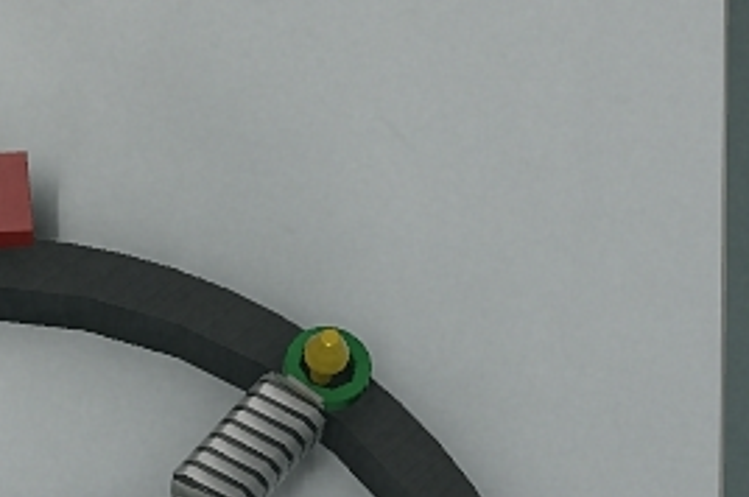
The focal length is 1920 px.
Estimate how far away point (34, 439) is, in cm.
39.8
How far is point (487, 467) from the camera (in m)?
0.406
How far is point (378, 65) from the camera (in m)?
0.449
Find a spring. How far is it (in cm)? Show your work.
Location: (261, 414)
Endpoints: (212, 428), (276, 487)
Size in the image = √((276 − 212)² + (487 − 428)²) = 87 px
Real size ≈ 1.7 cm
Distance from the camera = focal length × real size / size in the image = 1920 × 1.7 / 87 = 37.5 cm
